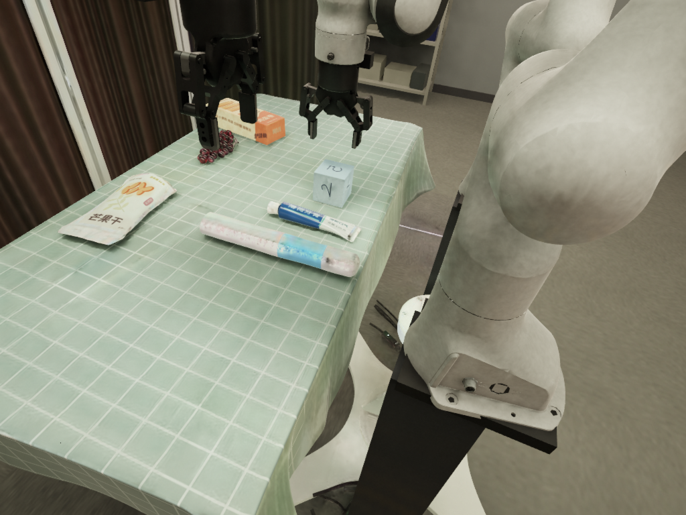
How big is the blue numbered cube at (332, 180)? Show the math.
Physical size ≈ 9.8 cm
Edge pixels: (327, 203), (337, 161)
Size in the image = sqrt((337 - 327)^2 + (203 - 161)^2) = 43 px
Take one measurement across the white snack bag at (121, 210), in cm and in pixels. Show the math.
Physical size ≈ 19.5 cm
Edge pixels: (84, 238), (164, 179)
Size in the image = sqrt((164 - 84)^2 + (238 - 179)^2) = 99 px
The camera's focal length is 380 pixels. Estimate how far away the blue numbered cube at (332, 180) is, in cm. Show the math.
Distance = focal length * physical size / size in the image = 380 * 9.8 / 43 = 86.6 cm
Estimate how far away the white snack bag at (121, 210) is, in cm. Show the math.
Distance = focal length * physical size / size in the image = 380 * 19.5 / 99 = 74.8 cm
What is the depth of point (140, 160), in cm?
118.0
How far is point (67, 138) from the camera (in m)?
0.897
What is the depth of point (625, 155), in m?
0.228
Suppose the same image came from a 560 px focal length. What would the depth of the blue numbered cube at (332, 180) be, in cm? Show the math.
Distance = focal length * physical size / size in the image = 560 * 9.8 / 43 = 127.6 cm
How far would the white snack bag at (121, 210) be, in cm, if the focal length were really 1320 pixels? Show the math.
Distance = focal length * physical size / size in the image = 1320 * 19.5 / 99 = 260.0 cm
